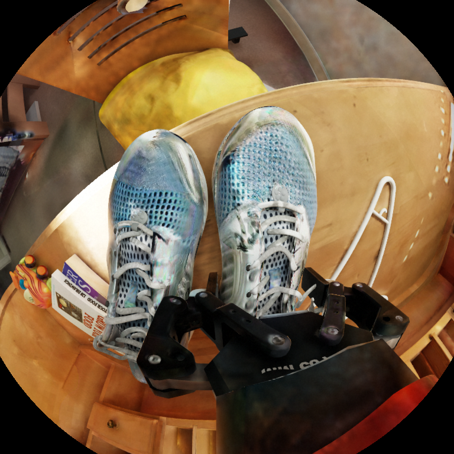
what's the in-plane offset to the white book at (92,315) from the tool tip's line
A rough figure will do.
Answer:
0.23 metres to the left and 0.09 metres down
The distance from the gripper fingertips to the white clothes hanger at (393,193) is what? A rough figure will do.
Answer:
0.22 metres
lateral/vertical alignment correction for the purple book at (81,272)
A rough figure will do.
Answer:
0.24 metres to the left and 0.02 metres down
